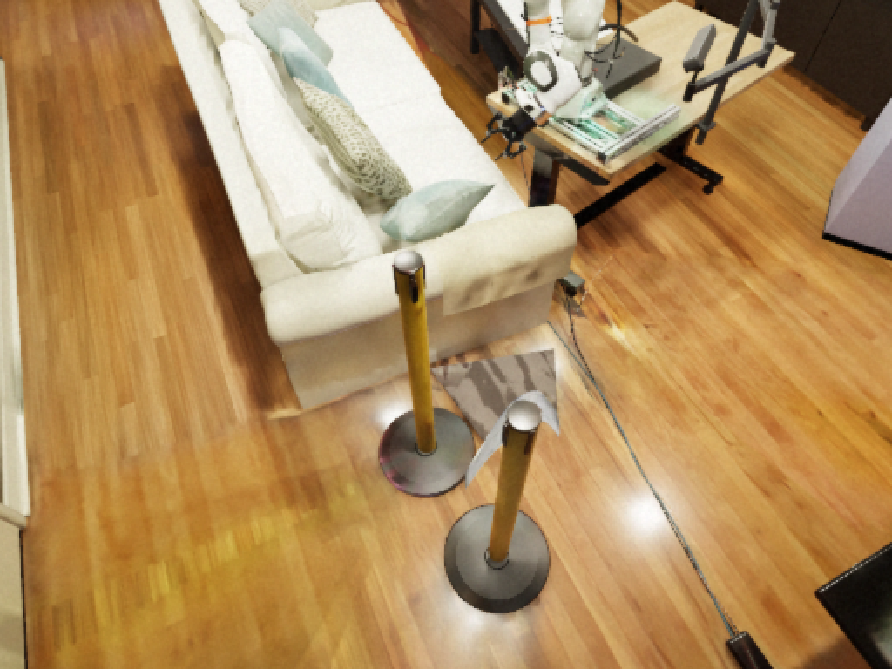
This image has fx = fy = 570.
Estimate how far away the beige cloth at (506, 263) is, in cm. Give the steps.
Real span: about 28.2 cm
Edge pixels: (491, 217), (517, 294)
Span in pixels = sqrt((517 - 491)^2 + (294 - 217)^2) = 81 px
Distance = focal length * real span / span in pixels = 570 * 28.2 / 81 = 198.4 cm
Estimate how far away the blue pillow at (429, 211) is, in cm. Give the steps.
Real span: about 38.9 cm
Edge pixels: (383, 229), (492, 187)
Span in pixels = sqrt((492 - 383)^2 + (229 - 187)^2) = 117 px
Distance = focal length * real span / span in pixels = 570 * 38.9 / 117 = 189.5 cm
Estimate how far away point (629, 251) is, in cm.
272.2
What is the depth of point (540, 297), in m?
2.278
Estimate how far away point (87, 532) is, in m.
1.942
